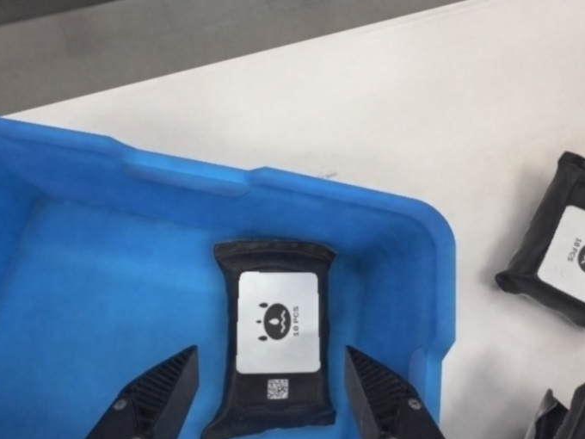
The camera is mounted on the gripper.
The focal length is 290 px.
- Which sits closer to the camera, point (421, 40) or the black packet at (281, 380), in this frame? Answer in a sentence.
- The black packet at (281, 380) is in front.
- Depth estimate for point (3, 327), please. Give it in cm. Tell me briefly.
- 20.4 cm.
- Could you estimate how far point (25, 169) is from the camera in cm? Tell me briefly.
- 19.2 cm or so.
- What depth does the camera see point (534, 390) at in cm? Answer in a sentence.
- It's roughly 22.4 cm from the lens.
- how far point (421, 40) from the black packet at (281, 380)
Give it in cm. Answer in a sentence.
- My estimate is 33.4 cm.
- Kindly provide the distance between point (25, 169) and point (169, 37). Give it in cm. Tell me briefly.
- Around 125.3 cm.
